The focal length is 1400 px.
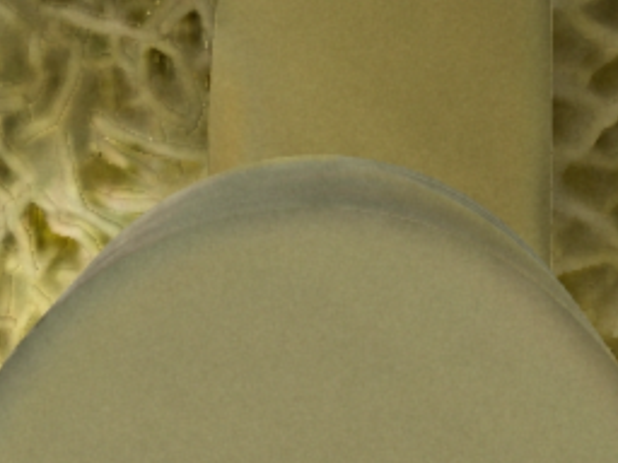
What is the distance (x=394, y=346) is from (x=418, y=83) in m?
0.148

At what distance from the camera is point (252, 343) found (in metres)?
0.128

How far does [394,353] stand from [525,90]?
0.151 metres

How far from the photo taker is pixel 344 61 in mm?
270

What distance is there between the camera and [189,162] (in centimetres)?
30.9

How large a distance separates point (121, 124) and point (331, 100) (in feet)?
0.186

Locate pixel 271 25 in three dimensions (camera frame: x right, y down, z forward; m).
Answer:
(-0.007, -0.040, 0.269)

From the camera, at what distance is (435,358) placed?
0.128m

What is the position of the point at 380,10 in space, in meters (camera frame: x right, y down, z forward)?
(0.014, -0.043, 0.269)

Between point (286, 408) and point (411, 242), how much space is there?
0.019 metres

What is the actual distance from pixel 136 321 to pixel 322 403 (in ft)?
0.061

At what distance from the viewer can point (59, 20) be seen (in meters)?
0.301

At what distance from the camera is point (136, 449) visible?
0.421 feet

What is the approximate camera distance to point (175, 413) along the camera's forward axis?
128mm

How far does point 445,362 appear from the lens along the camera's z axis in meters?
0.128

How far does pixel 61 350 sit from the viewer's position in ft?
0.419

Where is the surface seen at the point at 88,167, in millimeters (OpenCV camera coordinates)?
(-50, -14, 313)
